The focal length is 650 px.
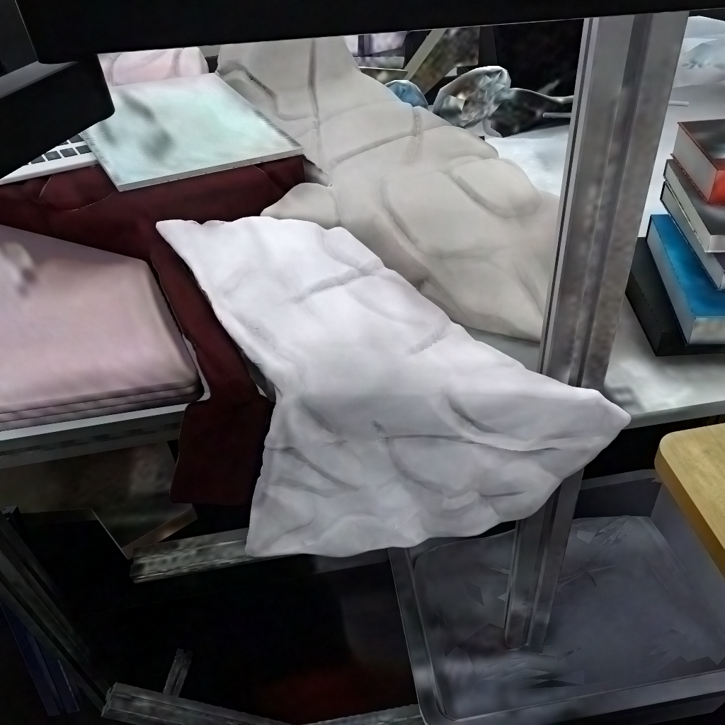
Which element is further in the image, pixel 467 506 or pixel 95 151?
pixel 95 151

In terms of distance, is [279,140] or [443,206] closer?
[443,206]

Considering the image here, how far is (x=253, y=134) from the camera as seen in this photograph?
2.742 ft

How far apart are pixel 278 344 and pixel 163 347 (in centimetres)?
11.2

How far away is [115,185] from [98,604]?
3.039 ft

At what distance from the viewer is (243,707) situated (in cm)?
116.2

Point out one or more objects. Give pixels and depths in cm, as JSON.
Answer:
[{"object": "white cloth", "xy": [466, 436], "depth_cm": 60.4}, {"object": "blue book", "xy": [683, 292], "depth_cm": 63.6}, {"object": "grey book", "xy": [689, 197], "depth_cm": 68.1}, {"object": "pale mint book", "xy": [138, 149], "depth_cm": 78.6}]

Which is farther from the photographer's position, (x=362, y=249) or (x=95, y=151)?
(x=95, y=151)

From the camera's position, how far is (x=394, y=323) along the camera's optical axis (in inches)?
26.10

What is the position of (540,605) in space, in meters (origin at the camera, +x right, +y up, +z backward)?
(0.233, -0.319, -0.852)

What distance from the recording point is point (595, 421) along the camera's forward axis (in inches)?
22.15

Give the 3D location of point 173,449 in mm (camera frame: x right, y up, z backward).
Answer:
(-334, -153, -1147)

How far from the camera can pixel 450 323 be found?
0.703m

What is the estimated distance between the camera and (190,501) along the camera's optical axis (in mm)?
705

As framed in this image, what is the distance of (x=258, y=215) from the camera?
2.614ft

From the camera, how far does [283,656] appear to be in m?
1.225

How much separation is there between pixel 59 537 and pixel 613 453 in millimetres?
1184

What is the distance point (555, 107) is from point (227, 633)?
1.128 meters
